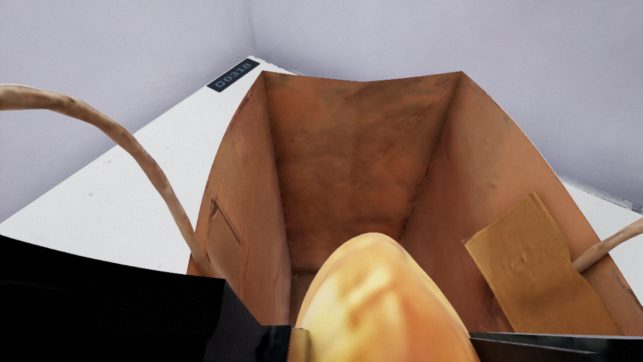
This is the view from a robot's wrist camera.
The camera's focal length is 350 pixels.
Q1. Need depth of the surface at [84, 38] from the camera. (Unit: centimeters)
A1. 47.2 centimeters

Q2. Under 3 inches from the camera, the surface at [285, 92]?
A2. No

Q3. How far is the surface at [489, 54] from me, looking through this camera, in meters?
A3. 0.493 meters

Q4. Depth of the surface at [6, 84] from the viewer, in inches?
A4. 2.4 inches

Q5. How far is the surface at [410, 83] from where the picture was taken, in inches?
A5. 7.7 inches

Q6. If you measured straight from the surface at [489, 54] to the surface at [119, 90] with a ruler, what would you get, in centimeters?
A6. 55.4 centimeters

